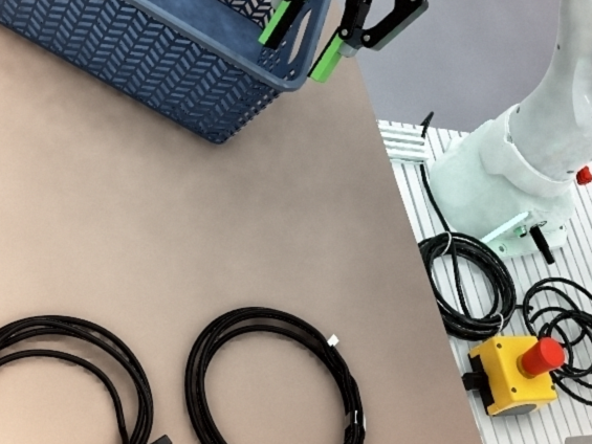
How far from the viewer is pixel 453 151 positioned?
1.35 metres

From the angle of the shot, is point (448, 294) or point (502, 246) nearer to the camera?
point (448, 294)

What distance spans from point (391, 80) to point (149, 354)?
1.94 metres

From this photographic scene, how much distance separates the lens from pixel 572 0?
1.12 meters

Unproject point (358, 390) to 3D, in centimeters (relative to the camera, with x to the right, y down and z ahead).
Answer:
(5.8, 15.6, 95.0)

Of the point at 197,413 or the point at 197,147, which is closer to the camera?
the point at 197,413

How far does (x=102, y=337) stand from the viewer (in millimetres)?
842

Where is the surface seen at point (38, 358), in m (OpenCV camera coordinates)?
(-0.202, 0.107, 0.804)

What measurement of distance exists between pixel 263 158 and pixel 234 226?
9.7 cm

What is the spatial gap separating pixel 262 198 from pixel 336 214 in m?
0.09

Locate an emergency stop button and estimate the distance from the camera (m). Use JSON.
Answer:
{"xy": [516, 387], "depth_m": 1.165}

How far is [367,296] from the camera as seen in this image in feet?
3.33

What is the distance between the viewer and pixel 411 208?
1.30 metres

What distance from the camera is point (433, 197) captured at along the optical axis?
52.09 inches

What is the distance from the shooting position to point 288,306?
95.8 cm

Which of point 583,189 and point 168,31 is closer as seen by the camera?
point 168,31

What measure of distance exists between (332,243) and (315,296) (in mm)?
70

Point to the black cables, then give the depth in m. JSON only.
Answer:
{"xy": [583, 401], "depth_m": 1.226}

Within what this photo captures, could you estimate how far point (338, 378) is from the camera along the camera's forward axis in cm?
93.5
